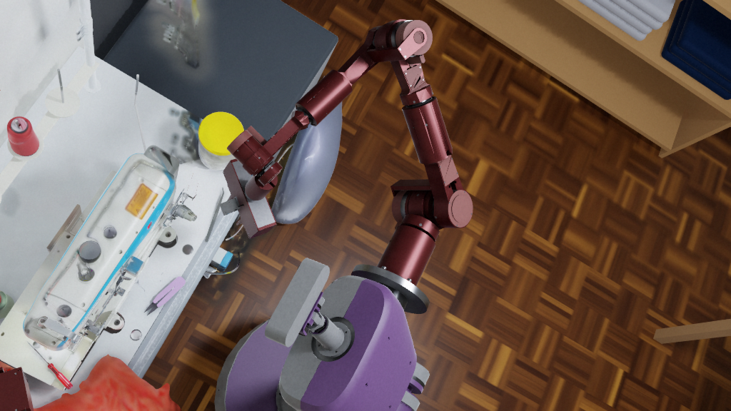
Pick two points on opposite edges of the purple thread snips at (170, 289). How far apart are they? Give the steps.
True size ≈ 10.2 cm
Endpoints: (150, 308), (183, 279)
Size in the image = √((183 − 150)² + (308 − 279)²) = 44 px
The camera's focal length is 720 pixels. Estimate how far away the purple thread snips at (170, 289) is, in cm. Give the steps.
Distance = focal length × true size / size in the image = 720 × 10.2 / 44 = 166.9 cm
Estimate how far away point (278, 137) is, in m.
1.39
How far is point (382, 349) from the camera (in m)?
1.36
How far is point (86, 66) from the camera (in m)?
1.66
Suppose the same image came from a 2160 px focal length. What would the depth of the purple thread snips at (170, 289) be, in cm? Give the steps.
Distance = focal length × true size / size in the image = 2160 × 10.2 / 44 = 500.7 cm
